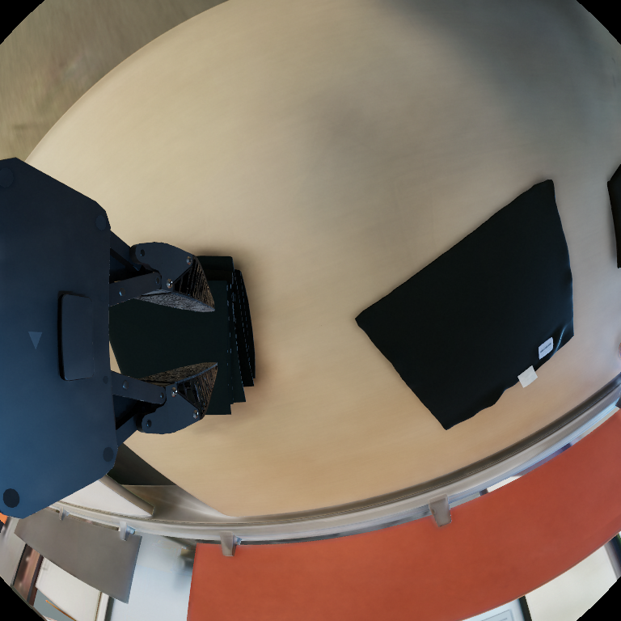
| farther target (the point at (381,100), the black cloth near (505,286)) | the black cloth near (505,286) |
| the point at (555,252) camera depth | 10.8 inches |
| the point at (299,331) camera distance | 12.7 inches |
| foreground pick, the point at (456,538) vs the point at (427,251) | the point at (427,251) |
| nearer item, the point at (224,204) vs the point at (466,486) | the point at (224,204) |
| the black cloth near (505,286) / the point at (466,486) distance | 21.0 inches |
